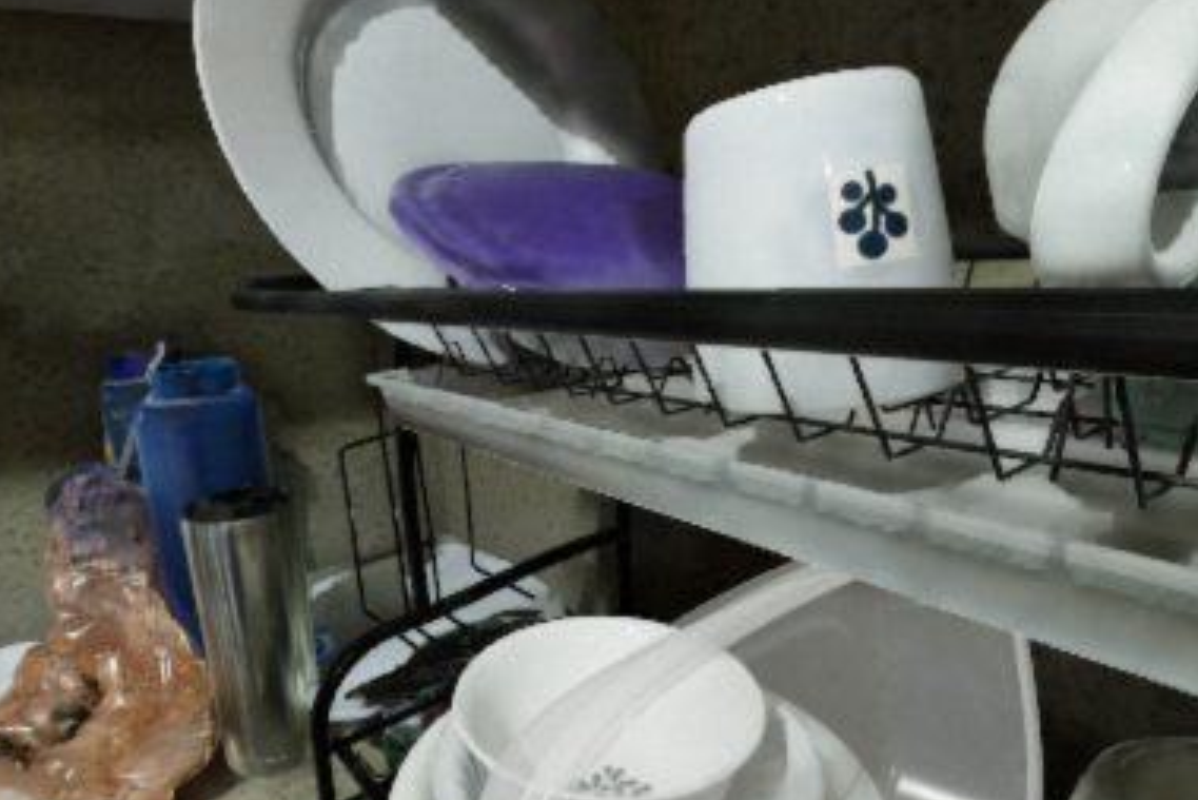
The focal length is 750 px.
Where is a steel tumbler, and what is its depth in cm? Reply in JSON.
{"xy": [254, 709], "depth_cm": 50.1}
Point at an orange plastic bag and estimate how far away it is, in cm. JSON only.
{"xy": [112, 732], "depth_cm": 49.9}
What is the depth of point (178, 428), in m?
0.526
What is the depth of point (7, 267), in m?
0.667
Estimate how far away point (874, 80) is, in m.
0.207
